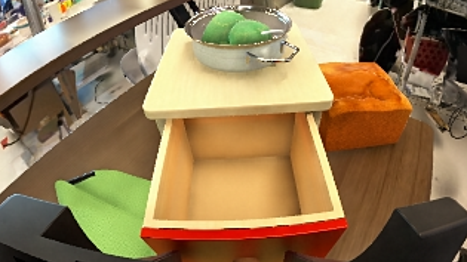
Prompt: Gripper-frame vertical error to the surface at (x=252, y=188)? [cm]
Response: The up/down offset of the surface at (x=252, y=188) from the tool axis, in the gripper's own frame, is 1.9 centimeters down.

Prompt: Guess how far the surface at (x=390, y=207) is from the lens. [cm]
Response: It's about 22.1 centimeters away.

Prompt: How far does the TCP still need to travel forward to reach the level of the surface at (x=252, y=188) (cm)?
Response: About 10.1 centimeters.

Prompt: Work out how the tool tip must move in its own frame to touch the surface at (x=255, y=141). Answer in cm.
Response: Measured from the fingertips in the gripper's frame, the surface at (x=255, y=141) lies 2.2 centimeters to the right, 1.9 centimeters up and 12.7 centimeters forward.

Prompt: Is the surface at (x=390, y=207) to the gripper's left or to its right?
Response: Right, that's it.

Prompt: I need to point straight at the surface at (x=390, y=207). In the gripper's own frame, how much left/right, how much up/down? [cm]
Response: Aligning the claw with the surface at (x=390, y=207) in gripper coordinates takes 15.9 centimeters to the right and 3.9 centimeters down.

